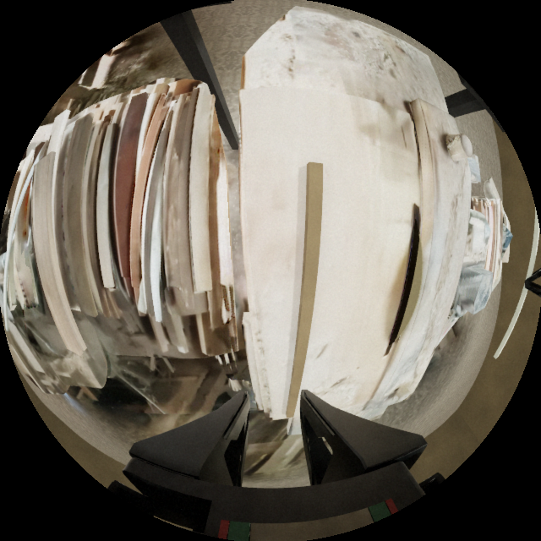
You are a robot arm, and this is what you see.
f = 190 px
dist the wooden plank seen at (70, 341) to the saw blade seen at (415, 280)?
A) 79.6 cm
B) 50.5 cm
B
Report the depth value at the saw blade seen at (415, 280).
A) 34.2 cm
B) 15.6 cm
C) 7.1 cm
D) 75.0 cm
B
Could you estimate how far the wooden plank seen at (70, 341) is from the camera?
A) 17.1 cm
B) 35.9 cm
A
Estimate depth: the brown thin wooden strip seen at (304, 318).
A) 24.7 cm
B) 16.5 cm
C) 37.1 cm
B
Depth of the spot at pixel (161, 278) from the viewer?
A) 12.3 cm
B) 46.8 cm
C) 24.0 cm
C
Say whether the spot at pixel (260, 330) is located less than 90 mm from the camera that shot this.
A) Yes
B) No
B
